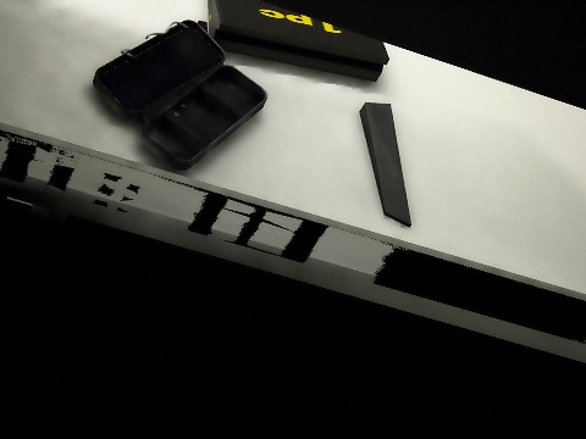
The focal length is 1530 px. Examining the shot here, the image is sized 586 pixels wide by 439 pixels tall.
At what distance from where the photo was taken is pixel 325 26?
2558 mm

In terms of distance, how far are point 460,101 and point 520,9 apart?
79.6 cm

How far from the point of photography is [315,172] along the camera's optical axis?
2.420m

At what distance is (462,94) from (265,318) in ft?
1.759

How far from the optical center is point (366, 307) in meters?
2.436

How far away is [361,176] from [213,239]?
0.308 m

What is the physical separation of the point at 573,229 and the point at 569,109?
10.79 inches

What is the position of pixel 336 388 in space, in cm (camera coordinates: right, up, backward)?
(7.5, -29.2, -263.4)

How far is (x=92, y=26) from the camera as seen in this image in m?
2.427

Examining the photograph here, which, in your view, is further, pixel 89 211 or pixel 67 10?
pixel 67 10

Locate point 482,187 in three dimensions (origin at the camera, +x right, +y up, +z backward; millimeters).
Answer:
(315, 54, -2534)

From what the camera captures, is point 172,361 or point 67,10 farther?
point 172,361

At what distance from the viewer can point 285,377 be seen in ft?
8.596

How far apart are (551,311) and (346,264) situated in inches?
12.90

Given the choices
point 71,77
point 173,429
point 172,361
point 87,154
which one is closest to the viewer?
point 87,154

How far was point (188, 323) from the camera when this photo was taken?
249.7 cm

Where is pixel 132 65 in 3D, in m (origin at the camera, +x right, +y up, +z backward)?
(-0.250, 0.240, -2.373)

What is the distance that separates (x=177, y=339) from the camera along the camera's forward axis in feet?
8.322

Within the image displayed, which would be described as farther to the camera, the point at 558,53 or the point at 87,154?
the point at 87,154

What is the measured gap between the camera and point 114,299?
8.067ft

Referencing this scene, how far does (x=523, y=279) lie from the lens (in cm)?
230.5

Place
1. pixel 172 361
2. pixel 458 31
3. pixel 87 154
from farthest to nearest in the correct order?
1. pixel 172 361
2. pixel 87 154
3. pixel 458 31

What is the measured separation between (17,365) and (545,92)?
3.733 ft
